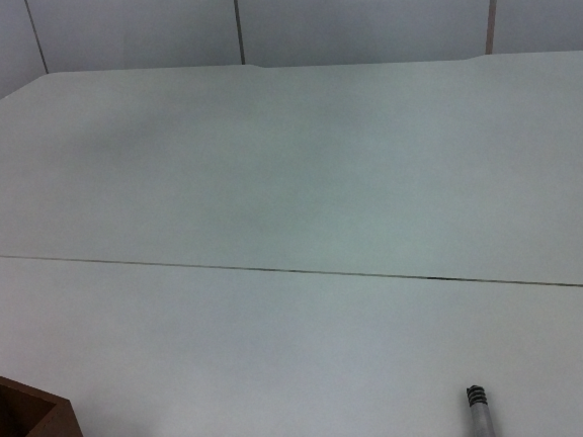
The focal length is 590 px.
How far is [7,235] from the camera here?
58.2 centimetres

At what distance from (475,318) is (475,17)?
0.652m

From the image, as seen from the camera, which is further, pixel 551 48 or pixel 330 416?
pixel 551 48

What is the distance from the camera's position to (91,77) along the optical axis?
1.057m

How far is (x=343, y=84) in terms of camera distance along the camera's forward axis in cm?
88.8

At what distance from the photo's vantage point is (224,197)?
61.0 cm

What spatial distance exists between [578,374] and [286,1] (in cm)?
76.9

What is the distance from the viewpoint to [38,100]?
0.966 m

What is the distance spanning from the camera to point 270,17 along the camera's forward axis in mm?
983

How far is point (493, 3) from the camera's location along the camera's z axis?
0.915m

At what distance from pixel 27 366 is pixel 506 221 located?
40.6cm

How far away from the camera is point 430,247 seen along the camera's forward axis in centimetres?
50.1

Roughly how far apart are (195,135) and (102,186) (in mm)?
158

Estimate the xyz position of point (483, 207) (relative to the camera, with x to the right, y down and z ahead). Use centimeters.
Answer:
(17.5, -1.0, 54.9)

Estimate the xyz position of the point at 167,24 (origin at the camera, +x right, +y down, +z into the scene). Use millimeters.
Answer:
(-217, -340, 1025)

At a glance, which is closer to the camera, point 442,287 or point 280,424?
point 280,424

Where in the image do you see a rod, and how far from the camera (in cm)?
(477, 406), 34.0 cm

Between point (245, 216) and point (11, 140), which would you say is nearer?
point (245, 216)
